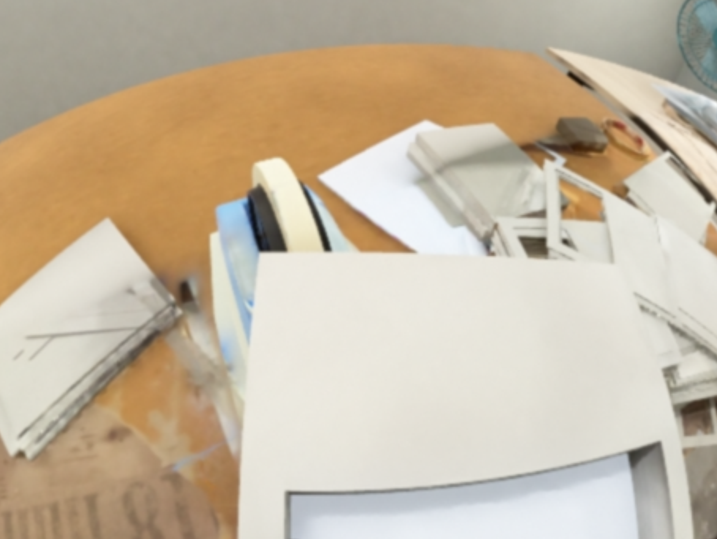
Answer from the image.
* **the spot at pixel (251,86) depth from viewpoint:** 43.6 cm
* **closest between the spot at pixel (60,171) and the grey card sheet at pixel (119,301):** the grey card sheet at pixel (119,301)
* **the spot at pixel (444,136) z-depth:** 32.9 cm
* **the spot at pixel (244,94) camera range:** 42.2 cm
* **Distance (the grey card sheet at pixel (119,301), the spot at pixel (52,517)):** 15.7 cm
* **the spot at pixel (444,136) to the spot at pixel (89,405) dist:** 35.7 cm
